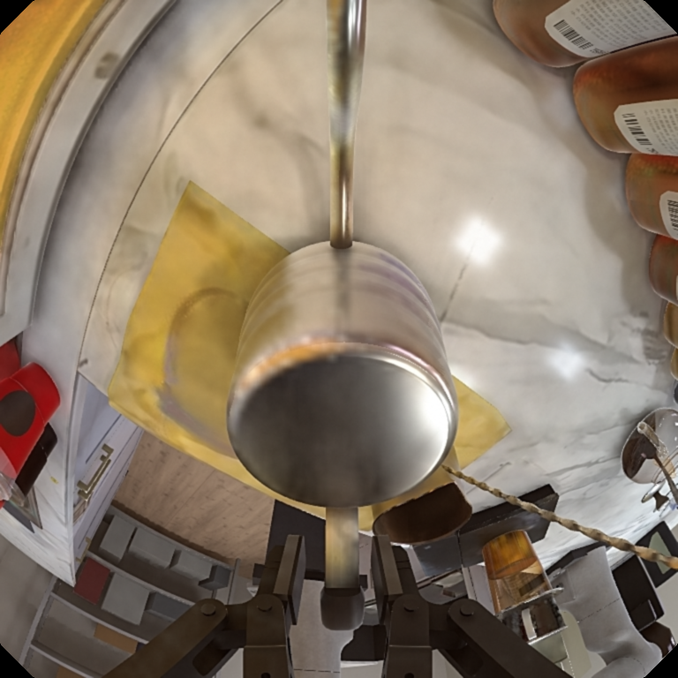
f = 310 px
Let me know whether the point at (448,195) is farther from the camera than 100 mm. (Y/N)

Y

What's the distance to the point at (281,352) from the camera position?

92 mm

What's the camera depth reading for the amber glass near (523,583)?

226 mm

Could you estimate how far the point at (266,319) is from the camera?

118 mm

